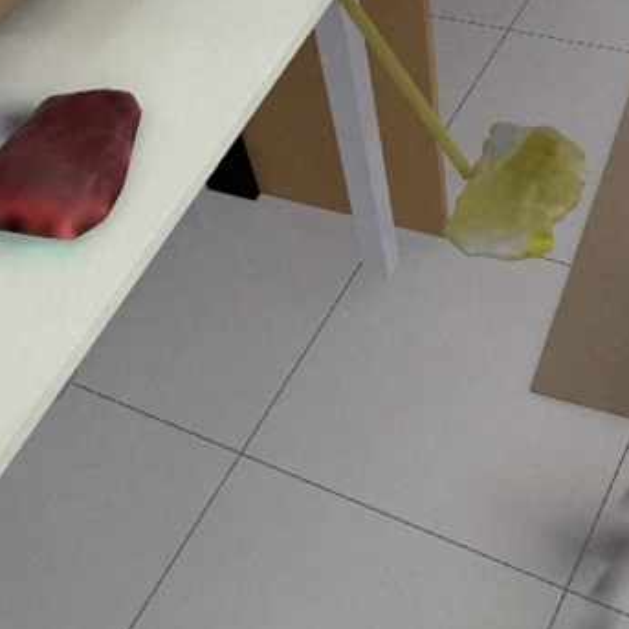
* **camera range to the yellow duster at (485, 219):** 0.70m
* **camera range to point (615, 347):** 1.29m
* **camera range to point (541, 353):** 1.31m
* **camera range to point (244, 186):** 1.58m
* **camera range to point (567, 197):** 0.70m
